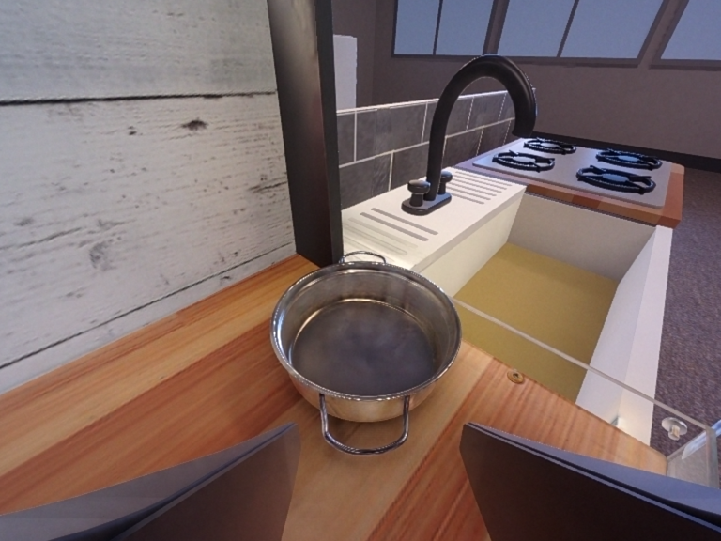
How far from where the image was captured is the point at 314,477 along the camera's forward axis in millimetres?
119

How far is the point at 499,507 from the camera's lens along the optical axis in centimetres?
6.8

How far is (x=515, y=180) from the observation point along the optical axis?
1.400 ft

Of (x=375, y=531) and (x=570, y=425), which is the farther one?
(x=570, y=425)

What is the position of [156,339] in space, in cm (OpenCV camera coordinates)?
(-11.9, 4.0, 17.3)

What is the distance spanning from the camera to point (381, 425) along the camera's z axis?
5.35 inches

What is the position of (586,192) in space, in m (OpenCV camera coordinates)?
(0.298, -0.104, 0.392)

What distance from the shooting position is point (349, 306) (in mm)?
199

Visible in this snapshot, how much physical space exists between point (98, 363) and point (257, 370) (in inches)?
3.38

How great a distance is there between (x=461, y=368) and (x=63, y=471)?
18.1 centimetres

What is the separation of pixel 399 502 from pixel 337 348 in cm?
7.7

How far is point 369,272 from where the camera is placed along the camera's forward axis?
0.636 ft

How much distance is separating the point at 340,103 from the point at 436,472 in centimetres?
110.7

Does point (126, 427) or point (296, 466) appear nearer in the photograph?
point (296, 466)

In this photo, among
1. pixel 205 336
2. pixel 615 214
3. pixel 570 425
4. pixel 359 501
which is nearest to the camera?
pixel 359 501

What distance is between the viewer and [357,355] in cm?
16.6

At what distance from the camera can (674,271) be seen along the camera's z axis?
118.9cm

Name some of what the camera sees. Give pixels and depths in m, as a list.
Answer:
- silver metal vessel (343, 321): 0.187 m
